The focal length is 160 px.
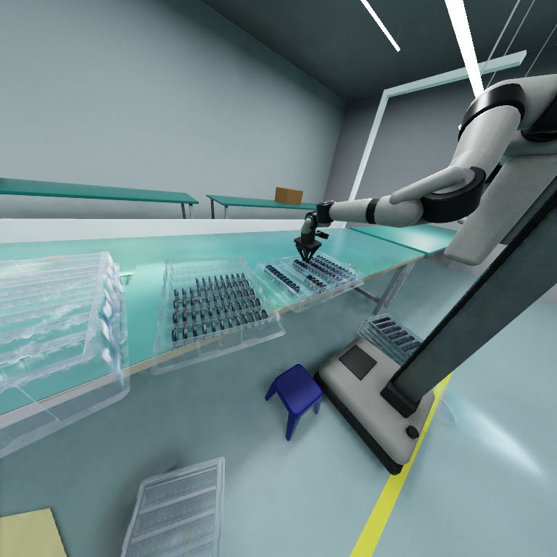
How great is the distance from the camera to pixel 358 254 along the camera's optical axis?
1136mm

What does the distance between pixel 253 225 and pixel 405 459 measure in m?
1.432

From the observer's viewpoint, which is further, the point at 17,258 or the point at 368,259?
the point at 368,259

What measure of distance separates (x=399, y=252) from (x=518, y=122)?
113.2 centimetres

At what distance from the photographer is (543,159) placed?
38.3 cm

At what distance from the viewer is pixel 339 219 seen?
1.598ft

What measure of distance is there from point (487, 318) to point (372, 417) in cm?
61.3

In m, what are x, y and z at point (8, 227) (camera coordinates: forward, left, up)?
(0.629, 1.035, 0.196)

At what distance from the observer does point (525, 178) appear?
405mm

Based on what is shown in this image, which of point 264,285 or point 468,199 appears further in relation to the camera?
point 264,285

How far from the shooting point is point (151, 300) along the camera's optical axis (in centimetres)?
48.7

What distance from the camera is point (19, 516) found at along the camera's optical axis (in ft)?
1.792

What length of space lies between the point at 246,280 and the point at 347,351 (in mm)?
856

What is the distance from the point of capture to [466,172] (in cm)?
29.5

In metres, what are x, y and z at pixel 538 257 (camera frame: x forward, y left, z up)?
(0.432, -0.684, 0.054)

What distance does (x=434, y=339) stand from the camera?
64.2 cm
